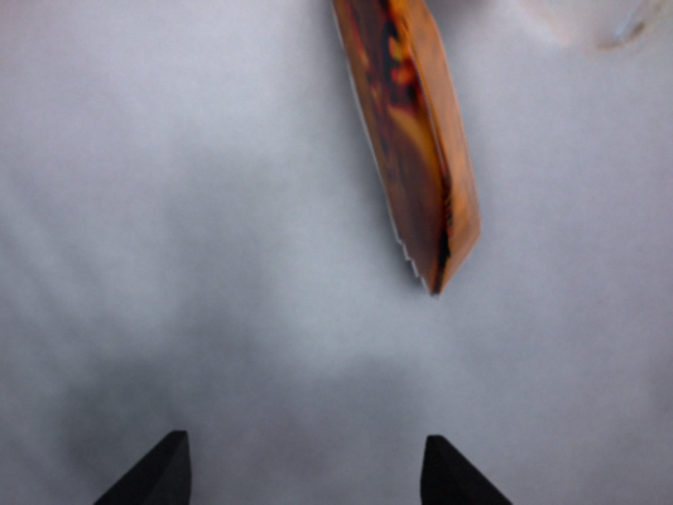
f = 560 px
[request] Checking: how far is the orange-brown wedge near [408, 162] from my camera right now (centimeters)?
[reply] 12.9 cm.
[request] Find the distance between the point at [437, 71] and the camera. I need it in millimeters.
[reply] 125 mm.
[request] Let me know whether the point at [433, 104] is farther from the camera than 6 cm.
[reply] Yes.
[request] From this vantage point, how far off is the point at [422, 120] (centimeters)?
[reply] 11.6 cm.
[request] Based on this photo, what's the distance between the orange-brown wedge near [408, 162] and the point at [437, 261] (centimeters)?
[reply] 2.8 cm.
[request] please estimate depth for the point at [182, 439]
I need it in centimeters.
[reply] 10.0 cm.
